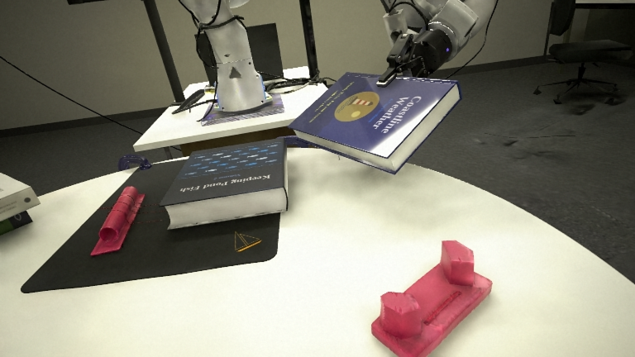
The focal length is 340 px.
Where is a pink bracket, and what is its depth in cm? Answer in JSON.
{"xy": [440, 287], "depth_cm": 37.5}
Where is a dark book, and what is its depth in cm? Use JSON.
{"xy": [231, 181], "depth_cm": 59.8}
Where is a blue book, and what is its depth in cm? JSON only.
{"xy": [347, 114], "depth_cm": 60.6}
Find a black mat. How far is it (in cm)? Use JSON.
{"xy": [222, 245], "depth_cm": 51.9}
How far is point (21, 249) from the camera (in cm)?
58.5
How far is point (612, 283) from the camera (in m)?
0.370
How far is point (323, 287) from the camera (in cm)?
41.9
